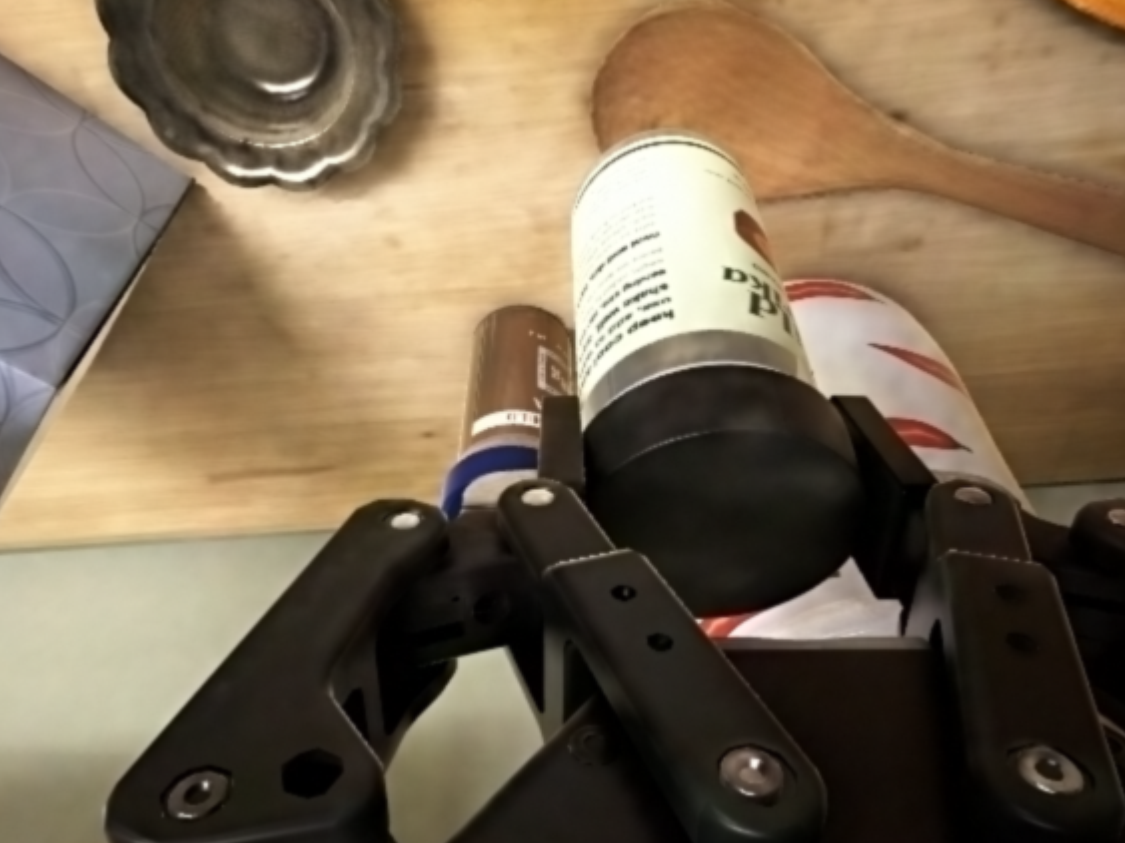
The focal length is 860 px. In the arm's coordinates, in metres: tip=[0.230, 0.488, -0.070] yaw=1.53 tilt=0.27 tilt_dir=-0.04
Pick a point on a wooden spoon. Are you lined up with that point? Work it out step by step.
Wooden spoon: at (646, 72)
Going straight down, the gripper lands at: (688, 400)
Offset right in the picture ≈ 0.005 m, after correcting for the viewing angle (in raw pixels, the point is left of the landing spot)
Offset up in the picture ≈ 0.009 m
Picture right, in the arm's axes = (cos(yaw), sin(yaw)) = (cos(1.53), sin(1.53)) = (0.041, 0.999)
Picture up, in the arm's axes = (-sin(yaw), cos(yaw)) = (-0.999, 0.041)
Move = offset right × picture right + offset up × picture up = 0.005 × (0.041, 0.999) + 0.009 × (-0.999, 0.041) = (-0.009, 0.005) m
New position = tip + move = (0.230, 0.488) + (-0.009, 0.005) = (0.221, 0.493) m
Distance to move = √((-0.009)² + 0.005²) = 0.010 m
Lined up (within 0.02 m)? 0.010 < 0.02, so yes
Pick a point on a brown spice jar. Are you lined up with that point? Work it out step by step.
Brown spice jar: at (512, 382)
Going straight down, the gripper lands at: (688, 400)
Offset right in the picture ≈ -0.041 m
Offset up in the picture ≈ -0.086 m, after correcting for the viewing angle (in raw pixels, the point is above the landing spot)
Picture right, in the arm's axes = (cos(yaw), sin(yaw)) = (cos(1.53), sin(1.53)) = (0.041, 0.999)
Picture up, in the arm's axes = (-sin(yaw), cos(yaw)) = (-0.999, 0.041)
Move = offset right × picture right + offset up × picture up = -0.041 × (0.041, 0.999) + (-0.086) × (-0.999, 0.041) = (0.084, -0.044) m
New position = tip + move = (0.230, 0.488) + (0.084, -0.044) = (0.314, 0.444) m
Distance to move = √(0.084² + (-0.044)²) = 0.095 m
Lined up (within 0.02 m)? 0.095 ≥ 0.02, so no
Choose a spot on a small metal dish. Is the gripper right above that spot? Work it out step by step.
Small metal dish: at (266, 98)
Going straight down, the gripper lands at: (688, 400)
Offset right in the picture ≈ -0.125 m
Offset up in the picture ≈ 0.000 m
Picture right, in the arm's axes = (cos(yaw), sin(yaw)) = (cos(1.53), sin(1.53)) = (0.041, 0.999)
Picture up, in the arm's axes = (-sin(yaw), cos(yaw)) = (-0.999, 0.041)
Move = offset right × picture right + offset up × picture up = -0.125 × (0.041, 0.999) + 0.000 × (-0.999, 0.041) = (-0.005, -0.125) m
New position = tip + move = (0.230, 0.488) + (-0.005, -0.125) = (0.225, 0.363) m
Distance to move = √((-0.005)² + (-0.125)²) = 0.125 m
Lined up (within 0.02 m)? 0.125 ≥ 0.02, so no
